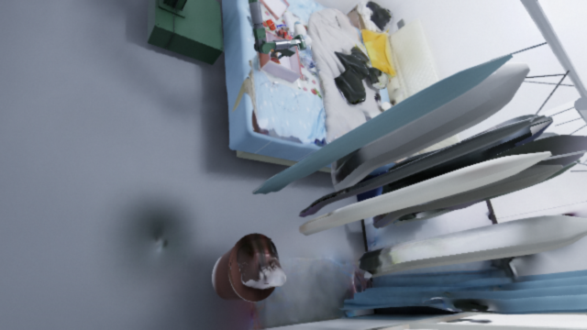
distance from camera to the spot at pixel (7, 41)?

5.5ft

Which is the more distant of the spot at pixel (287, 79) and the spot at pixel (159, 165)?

the spot at pixel (287, 79)

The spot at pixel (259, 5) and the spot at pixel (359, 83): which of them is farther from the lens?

the spot at pixel (359, 83)

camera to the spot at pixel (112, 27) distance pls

6.9ft

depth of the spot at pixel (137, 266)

5.5ft

